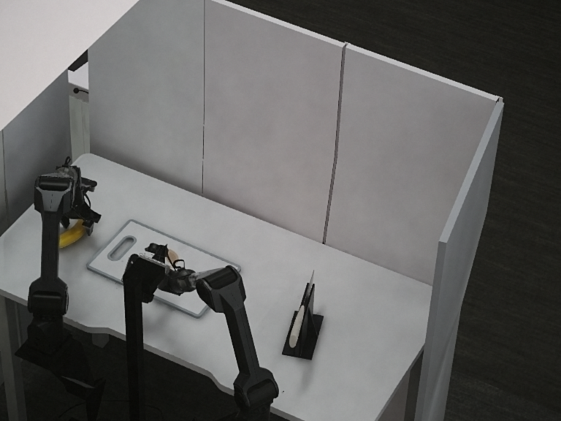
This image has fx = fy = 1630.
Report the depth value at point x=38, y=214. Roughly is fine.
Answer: 4.6 meters
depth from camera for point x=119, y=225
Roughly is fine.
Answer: 4.6 meters
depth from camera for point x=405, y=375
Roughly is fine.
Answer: 4.2 meters
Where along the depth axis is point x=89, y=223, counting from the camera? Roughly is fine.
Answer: 4.4 meters
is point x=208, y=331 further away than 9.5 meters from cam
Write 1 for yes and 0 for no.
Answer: 0
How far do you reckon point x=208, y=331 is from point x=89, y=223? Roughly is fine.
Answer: 0.5 meters
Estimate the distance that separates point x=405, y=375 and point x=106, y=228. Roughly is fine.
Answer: 1.0 meters
